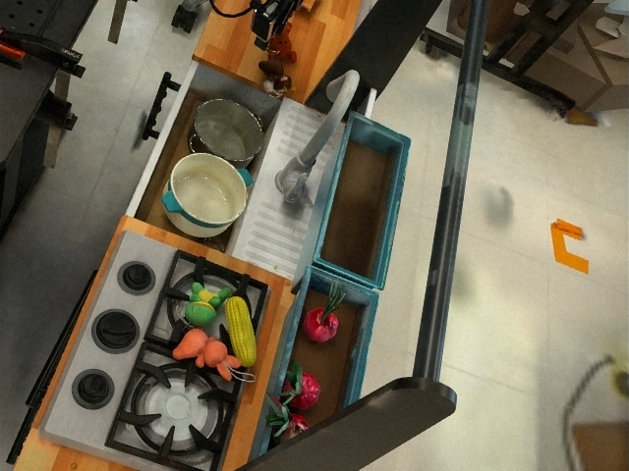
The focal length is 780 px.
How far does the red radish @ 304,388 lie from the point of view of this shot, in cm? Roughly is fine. About 88 cm.
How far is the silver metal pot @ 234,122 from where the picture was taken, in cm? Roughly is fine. About 135 cm.
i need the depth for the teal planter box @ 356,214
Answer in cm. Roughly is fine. About 108 cm.
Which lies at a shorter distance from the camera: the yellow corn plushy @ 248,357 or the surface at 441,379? The yellow corn plushy @ 248,357.
